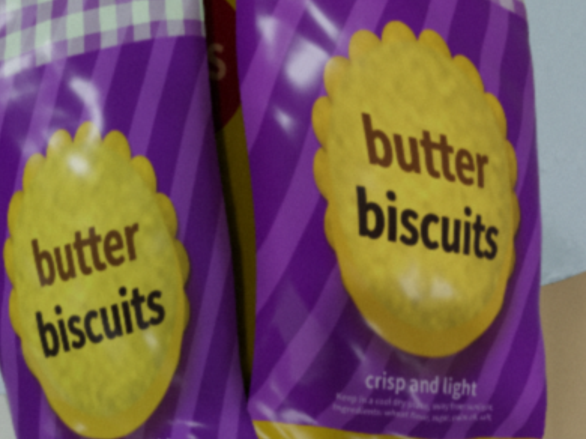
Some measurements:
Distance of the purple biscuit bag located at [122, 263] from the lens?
It's roughly 11.9 cm from the lens.
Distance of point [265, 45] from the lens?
It's roughly 12.9 cm from the lens.
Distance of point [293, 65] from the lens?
It's roughly 12.8 cm from the lens.
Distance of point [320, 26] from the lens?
It's roughly 12.6 cm from the lens.
